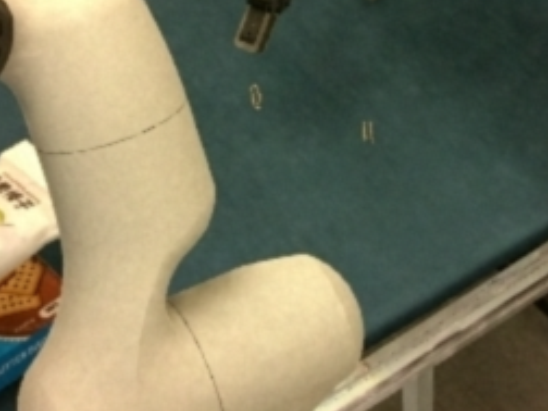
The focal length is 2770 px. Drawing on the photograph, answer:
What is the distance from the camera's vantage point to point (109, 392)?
1.895m

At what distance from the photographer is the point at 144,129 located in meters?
1.858

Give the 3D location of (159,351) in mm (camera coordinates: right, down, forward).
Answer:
(-78, 100, 1901)

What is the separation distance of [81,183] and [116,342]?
113mm

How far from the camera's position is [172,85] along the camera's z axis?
6.160 ft

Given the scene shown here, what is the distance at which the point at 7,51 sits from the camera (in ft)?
5.990

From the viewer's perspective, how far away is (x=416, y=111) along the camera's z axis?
255.9 cm

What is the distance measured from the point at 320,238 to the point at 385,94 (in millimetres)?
179

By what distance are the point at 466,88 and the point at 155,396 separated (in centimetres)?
76.1

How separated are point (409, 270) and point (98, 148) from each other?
64.2 centimetres

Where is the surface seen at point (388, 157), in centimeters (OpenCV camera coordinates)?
(10.4, -4.4, 252.6)

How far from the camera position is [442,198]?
2.493 metres

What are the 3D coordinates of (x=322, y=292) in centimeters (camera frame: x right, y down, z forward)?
(3.4, 6.1, 194.8)

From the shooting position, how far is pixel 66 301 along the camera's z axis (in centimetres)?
191.8

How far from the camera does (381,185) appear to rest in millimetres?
2505

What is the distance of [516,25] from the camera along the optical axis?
2.623 meters
